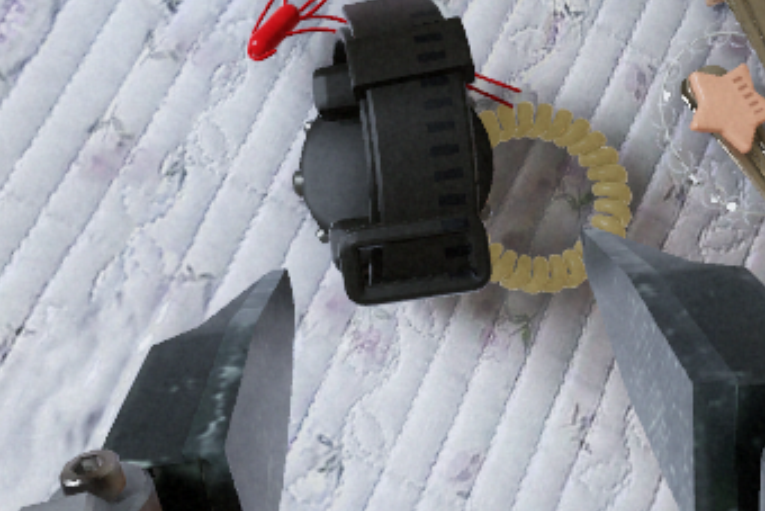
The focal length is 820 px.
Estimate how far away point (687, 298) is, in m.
0.097
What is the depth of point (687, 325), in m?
0.090
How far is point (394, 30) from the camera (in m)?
0.171
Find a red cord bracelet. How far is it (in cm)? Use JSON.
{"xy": [275, 25], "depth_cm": 21.0}
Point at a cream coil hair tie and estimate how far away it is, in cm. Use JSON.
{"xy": [599, 163], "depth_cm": 22.6}
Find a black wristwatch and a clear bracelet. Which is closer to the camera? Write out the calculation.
Black wristwatch: pixel (394, 149), depth ≈ 16.4 cm
Clear bracelet: pixel (662, 97), depth ≈ 23.4 cm
Comparison: 16.4 < 23.4
Answer: black wristwatch
